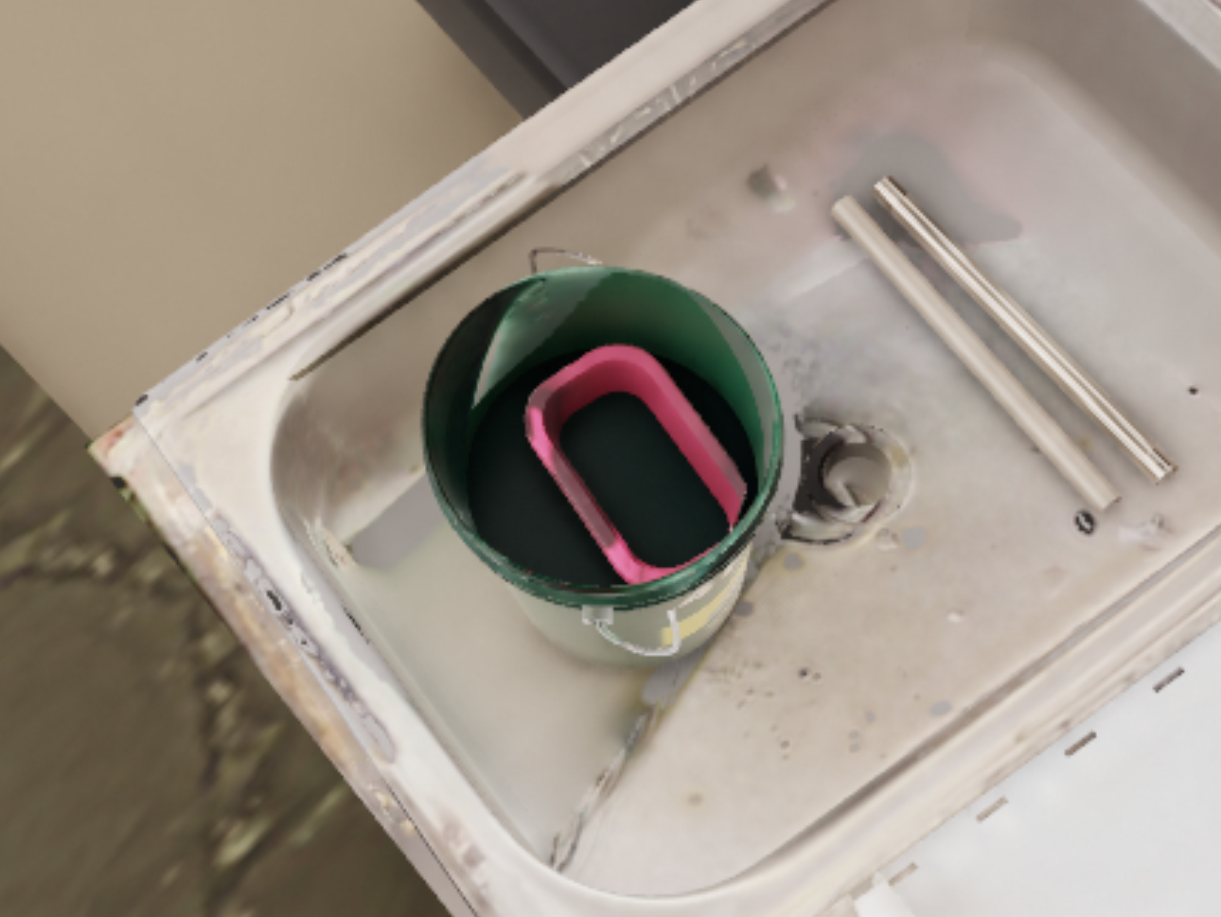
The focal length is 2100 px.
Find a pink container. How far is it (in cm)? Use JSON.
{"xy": [555, 407], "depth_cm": 109.3}
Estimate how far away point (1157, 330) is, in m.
1.199
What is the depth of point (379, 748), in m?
1.043
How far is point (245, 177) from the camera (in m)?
2.062
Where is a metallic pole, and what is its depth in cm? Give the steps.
Location: (946, 245)
Endpoints: (877, 184), (1166, 473)
Apparent size = √((1166 - 877)² + (473 - 184)²) = 409 px
Physical size ≈ 23.2 cm
Distance = focal length × physical size / apparent size = 2100 × 23.2 / 409 = 119.1 cm
